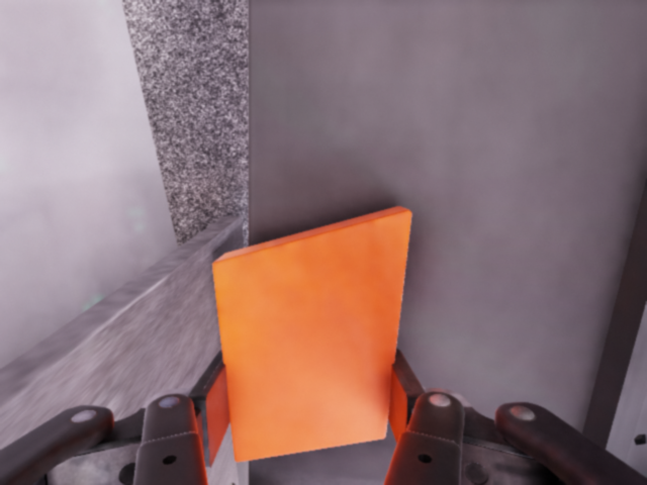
Input: What distance separates the orange block at pixel [346, 281] from the camera?
a. 19.4 centimetres b. 11.6 centimetres
Output: b.
Input: What distance separates the spot at pixel [561, 18] from the camera?
a. 5.9 centimetres b. 3.2 centimetres c. 11.2 centimetres d. 21.1 centimetres
Output: c.
Input: What distance separates the spot at pixel [199, 178] from the camera?
a. 149.3 centimetres b. 93.0 centimetres
Output: b.
Input: What distance separates the spot at pixel [233, 349] from the camera?
a. 12.1 centimetres b. 19.2 centimetres c. 7.6 centimetres
Output: a.
Input: What distance separates the spot at pixel [8, 429] from the camera?
a. 55.9 centimetres b. 26.6 centimetres c. 117.7 centimetres
Output: b.
Input: What distance separates the spot at pixel [363, 37] from the camera?
a. 11.5 centimetres b. 20.1 centimetres
Output: a.
